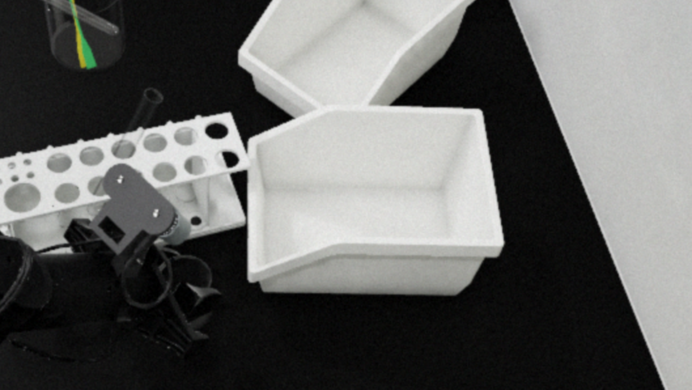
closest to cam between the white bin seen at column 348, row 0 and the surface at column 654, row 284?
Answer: The surface at column 654, row 284
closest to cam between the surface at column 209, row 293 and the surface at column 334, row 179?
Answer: The surface at column 209, row 293
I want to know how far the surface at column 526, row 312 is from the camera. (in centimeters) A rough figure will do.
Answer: 101 centimeters
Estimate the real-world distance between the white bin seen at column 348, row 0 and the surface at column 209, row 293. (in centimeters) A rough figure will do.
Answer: 45 centimeters
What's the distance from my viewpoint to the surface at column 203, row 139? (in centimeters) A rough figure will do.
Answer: 96 centimeters
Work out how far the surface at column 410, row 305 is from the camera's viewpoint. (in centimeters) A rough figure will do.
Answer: 100 centimeters
